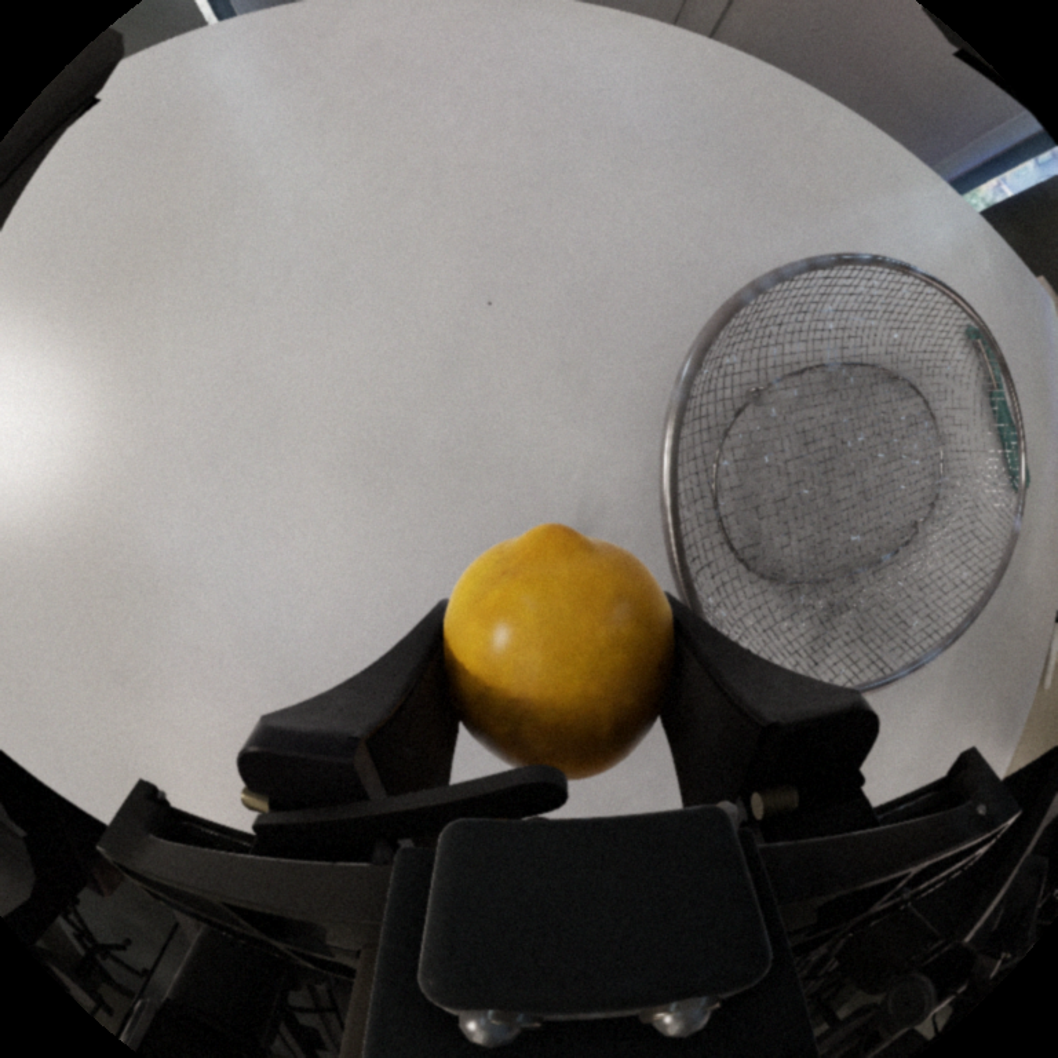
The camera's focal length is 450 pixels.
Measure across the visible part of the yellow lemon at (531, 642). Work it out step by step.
Physical size: about 5.2 cm
Edge pixels: (446, 610), (666, 694)
Size in pixels = sqrt((666 - 446)^2 + (694 - 610)^2) = 235 px
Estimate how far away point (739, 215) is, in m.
0.211
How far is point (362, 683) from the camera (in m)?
0.076
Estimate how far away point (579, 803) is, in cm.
22.7
